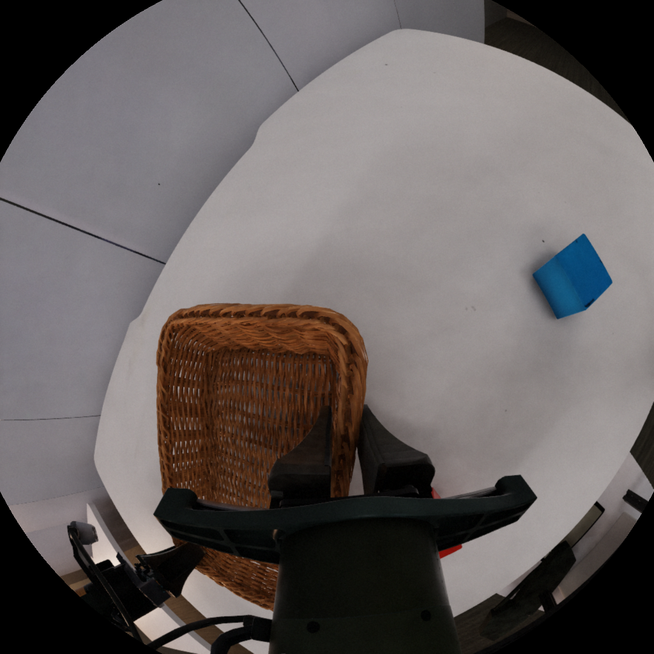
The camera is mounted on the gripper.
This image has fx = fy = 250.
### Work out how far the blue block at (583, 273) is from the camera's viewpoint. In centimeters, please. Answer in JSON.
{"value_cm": 12.3}

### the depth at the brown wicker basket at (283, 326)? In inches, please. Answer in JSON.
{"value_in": 6.5}

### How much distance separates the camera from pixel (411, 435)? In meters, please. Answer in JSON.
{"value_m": 0.202}

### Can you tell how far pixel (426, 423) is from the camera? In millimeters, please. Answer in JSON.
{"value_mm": 199}

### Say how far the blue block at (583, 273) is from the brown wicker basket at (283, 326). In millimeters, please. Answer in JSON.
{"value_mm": 240}

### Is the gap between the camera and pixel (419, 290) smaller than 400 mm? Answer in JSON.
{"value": true}

